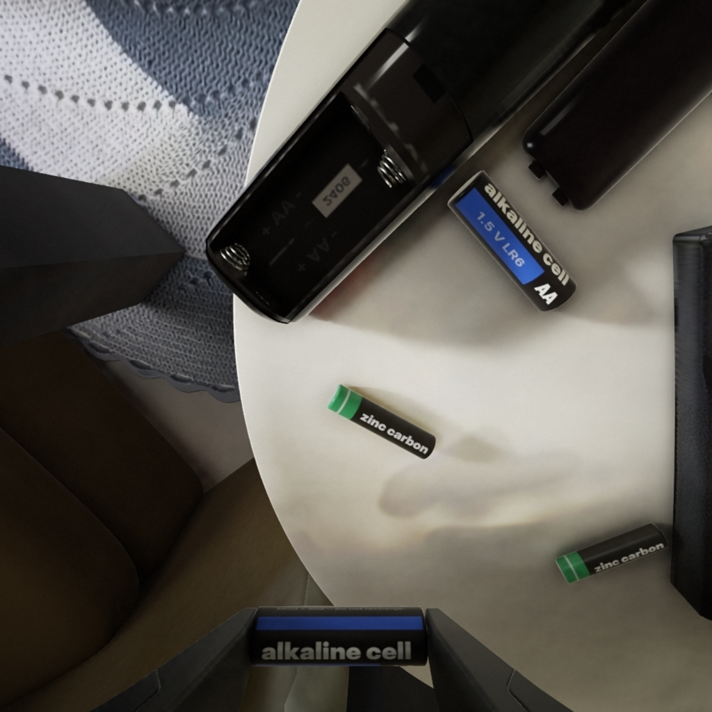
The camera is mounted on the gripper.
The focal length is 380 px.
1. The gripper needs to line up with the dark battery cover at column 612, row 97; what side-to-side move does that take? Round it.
8 centimeters right.
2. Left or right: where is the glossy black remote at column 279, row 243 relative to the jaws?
Left.
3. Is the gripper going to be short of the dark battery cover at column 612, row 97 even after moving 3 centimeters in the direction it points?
No.
